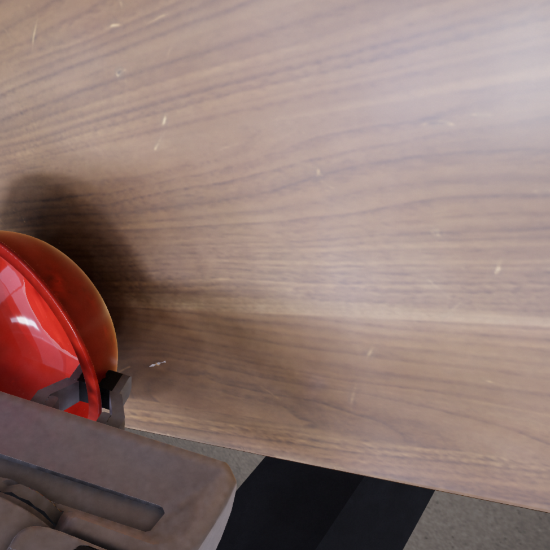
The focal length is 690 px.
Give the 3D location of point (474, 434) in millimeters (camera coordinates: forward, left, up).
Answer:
(348, -101, -81)

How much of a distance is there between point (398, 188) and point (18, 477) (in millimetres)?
235

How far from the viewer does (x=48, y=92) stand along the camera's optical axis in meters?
0.41

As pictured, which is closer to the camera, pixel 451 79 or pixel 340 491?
pixel 451 79

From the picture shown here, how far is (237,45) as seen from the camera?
0.32 metres

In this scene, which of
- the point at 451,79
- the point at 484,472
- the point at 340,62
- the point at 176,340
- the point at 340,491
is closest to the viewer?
the point at 451,79

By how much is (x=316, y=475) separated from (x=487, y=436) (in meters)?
0.47

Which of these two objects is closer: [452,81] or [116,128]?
[452,81]

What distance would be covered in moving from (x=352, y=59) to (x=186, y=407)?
0.28 metres

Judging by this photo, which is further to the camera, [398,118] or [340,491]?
[340,491]

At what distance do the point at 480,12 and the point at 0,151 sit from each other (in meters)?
0.33

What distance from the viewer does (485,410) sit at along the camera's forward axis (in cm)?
33.7

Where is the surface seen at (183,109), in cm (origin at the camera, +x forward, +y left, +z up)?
(35.5, 4.7, 8.5)

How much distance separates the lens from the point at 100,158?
1.333ft

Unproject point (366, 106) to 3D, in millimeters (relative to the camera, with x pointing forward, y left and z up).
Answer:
(298, -40, 73)

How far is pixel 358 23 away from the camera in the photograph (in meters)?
0.28

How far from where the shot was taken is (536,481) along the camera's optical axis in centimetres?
34.0

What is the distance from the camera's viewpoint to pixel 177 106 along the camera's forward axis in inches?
14.01

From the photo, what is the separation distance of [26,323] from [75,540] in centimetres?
23.7

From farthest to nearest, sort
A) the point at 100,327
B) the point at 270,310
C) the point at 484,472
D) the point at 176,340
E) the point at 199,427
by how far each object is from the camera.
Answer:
the point at 199,427 > the point at 176,340 > the point at 100,327 > the point at 270,310 > the point at 484,472

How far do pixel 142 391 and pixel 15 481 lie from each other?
0.557ft

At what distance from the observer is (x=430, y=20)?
0.873 ft

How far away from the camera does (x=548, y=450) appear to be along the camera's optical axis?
32.8 centimetres
